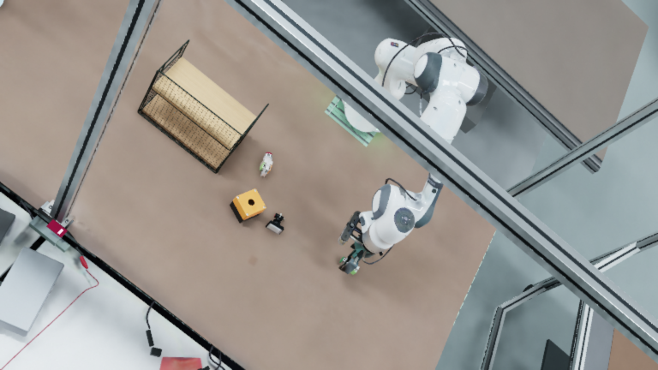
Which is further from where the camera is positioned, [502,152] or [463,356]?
[502,152]

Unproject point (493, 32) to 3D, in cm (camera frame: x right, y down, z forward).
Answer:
(73.3, -67.6, 320.0)

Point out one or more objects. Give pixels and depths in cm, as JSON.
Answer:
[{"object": "black wire shelf", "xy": [215, 131], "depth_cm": 213.8}]

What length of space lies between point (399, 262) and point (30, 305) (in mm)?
1179

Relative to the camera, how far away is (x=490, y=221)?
1146 mm

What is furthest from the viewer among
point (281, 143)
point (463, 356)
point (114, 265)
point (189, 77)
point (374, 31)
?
point (374, 31)

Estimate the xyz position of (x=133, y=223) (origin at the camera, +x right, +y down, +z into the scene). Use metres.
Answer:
(-0.564, 0.112, 2.075)

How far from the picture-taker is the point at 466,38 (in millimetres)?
3103

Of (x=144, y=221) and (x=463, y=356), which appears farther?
(x=463, y=356)

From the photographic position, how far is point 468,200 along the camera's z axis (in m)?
1.138

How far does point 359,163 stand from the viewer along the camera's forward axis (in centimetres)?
254.8

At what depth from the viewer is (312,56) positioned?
3.552 ft

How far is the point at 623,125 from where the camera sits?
7.574 feet

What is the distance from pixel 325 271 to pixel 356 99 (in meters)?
1.267

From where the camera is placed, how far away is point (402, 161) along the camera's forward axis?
2.643 meters

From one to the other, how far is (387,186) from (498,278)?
172.8 cm

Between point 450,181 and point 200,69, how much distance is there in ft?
4.811

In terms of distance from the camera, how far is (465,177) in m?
1.112
